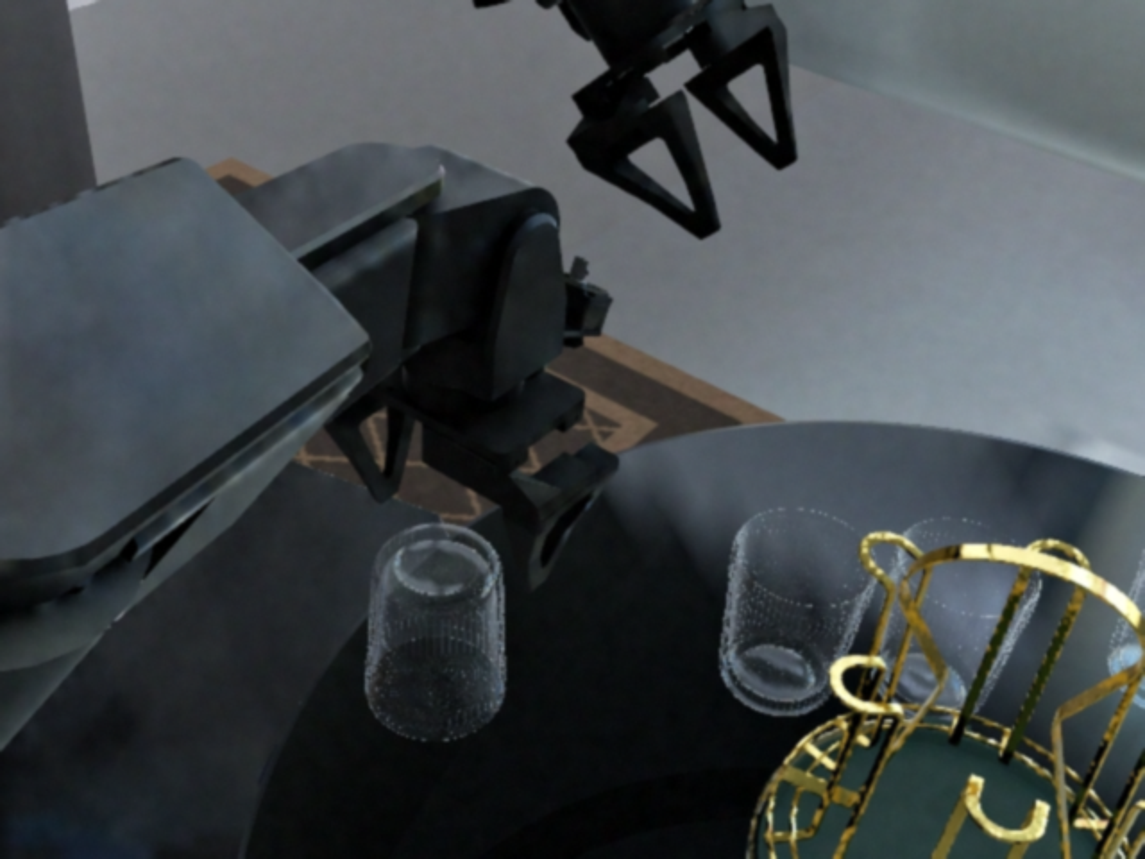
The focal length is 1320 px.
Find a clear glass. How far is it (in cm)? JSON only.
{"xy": [782, 629], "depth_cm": 70.1}
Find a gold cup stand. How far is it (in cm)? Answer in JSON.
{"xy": [931, 793], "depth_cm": 71.5}
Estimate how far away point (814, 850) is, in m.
0.68
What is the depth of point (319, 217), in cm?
44.9
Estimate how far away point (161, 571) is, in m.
0.38
